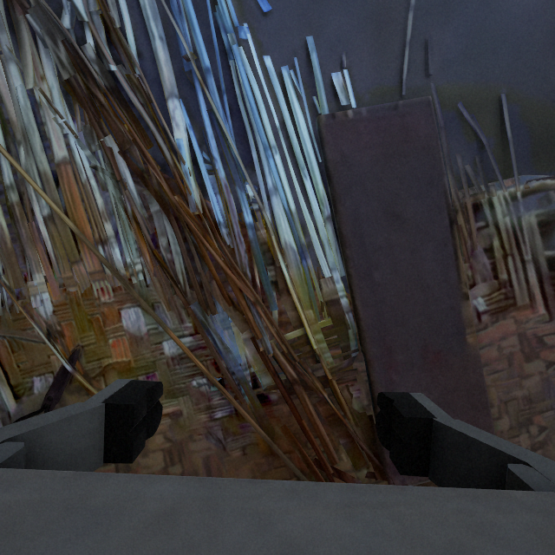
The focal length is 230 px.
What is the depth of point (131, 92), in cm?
33.5
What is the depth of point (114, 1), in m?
0.34
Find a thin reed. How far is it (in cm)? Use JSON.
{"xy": [57, 349], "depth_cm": 34.9}
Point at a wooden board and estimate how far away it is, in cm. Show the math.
Location: (381, 238)
Edge pixels: (348, 286), (462, 264)
Span in the image = √((462 − 348)² + (286 − 264)²) = 116 px
Real span ≈ 17.7 cm
Depth = focal length × real span ÷ span in the image = 230 × 17.7 ÷ 116 = 35.1 cm
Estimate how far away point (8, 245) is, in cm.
34.4
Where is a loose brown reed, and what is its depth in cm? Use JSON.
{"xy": [229, 271], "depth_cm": 31.4}
